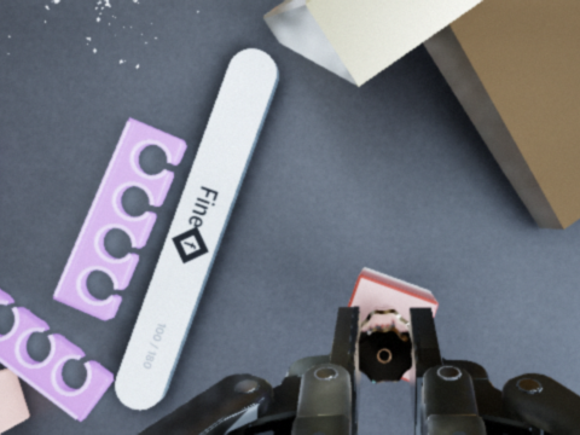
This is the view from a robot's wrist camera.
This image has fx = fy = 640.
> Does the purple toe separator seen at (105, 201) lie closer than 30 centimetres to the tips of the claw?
yes
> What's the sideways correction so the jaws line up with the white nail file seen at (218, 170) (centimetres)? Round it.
left: 8
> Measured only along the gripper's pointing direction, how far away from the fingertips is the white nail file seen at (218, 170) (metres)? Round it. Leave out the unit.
0.11
